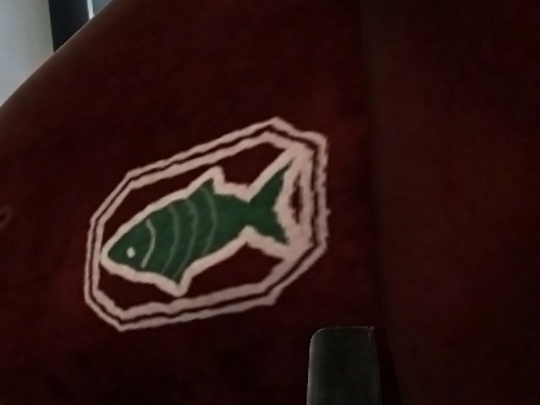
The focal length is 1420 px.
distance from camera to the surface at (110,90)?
29.7 cm
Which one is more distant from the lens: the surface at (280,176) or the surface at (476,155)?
The surface at (280,176)
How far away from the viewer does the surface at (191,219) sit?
27.3 cm
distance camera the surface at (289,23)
27.4 cm
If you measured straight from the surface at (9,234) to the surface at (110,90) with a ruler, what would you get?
3.6 cm
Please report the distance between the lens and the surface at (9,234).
30.1 cm
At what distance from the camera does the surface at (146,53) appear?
29.5 cm
